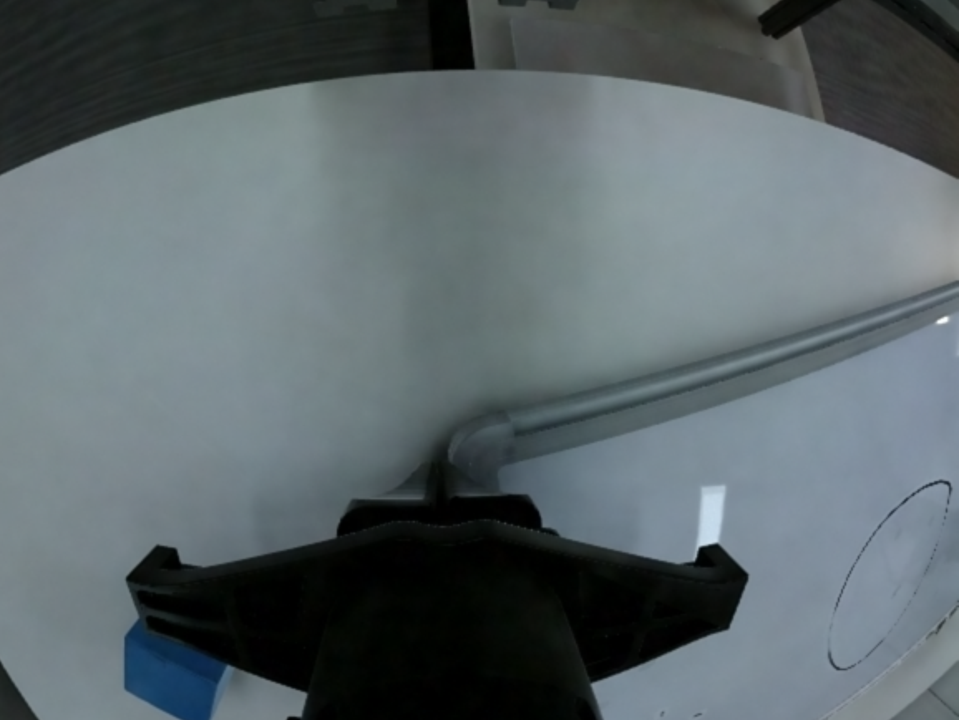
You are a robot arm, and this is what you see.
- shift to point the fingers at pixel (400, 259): 14 millimeters left, then 92 millimeters up.
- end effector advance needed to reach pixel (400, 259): 7 millimeters.
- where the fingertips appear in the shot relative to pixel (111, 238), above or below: Below.
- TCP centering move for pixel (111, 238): 150 millimeters left, then 109 millimeters up.
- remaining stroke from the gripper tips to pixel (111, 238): 7 millimeters.
